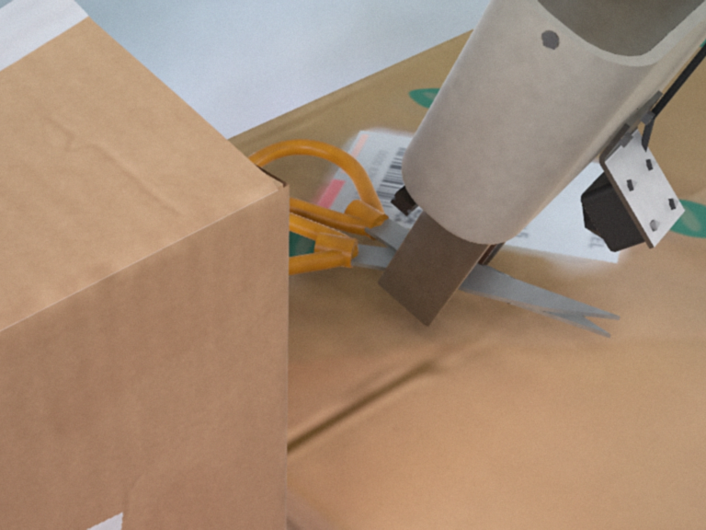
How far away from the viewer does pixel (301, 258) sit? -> Approximately 0.484 m.
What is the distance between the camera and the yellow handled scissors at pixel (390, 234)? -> Approximately 0.502 m.
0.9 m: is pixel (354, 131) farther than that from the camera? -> No.
